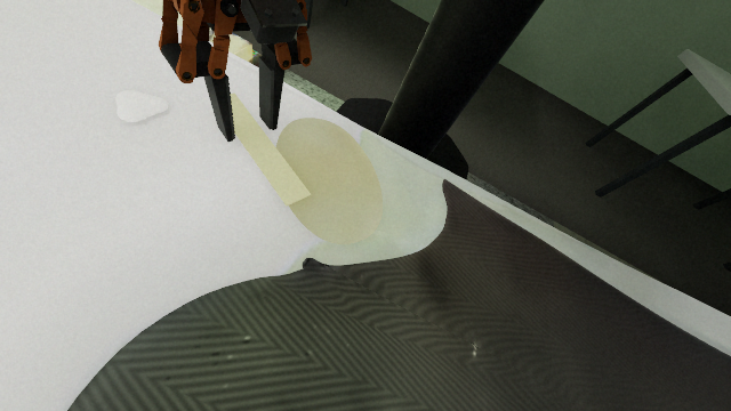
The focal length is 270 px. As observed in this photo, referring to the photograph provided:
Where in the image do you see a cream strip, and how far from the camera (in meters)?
[265, 161], 0.249 meters

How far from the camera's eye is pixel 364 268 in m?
0.226

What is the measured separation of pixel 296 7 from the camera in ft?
0.500

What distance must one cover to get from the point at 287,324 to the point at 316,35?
204.8 centimetres

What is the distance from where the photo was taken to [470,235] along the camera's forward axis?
28.3 centimetres

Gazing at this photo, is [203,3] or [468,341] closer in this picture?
[203,3]

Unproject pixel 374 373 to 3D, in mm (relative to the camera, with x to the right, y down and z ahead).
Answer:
(6, 117, 187)

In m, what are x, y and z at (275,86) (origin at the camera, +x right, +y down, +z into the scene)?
(-0.076, -0.101, 0.227)

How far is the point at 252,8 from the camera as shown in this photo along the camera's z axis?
140 mm

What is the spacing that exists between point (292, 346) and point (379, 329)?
0.210 ft

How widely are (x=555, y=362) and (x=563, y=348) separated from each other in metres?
0.019

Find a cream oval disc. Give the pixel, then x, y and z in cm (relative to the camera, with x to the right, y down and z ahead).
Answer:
[346,204], at (-1.8, -0.1, 25.5)

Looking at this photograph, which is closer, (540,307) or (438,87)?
(540,307)

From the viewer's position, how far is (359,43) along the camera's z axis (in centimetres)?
192.9

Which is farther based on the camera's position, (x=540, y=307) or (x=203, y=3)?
(x=540, y=307)

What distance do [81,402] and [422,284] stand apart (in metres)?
0.220

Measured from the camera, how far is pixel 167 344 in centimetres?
16.1

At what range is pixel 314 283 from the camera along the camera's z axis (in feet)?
0.680

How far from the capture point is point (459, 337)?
22.1cm
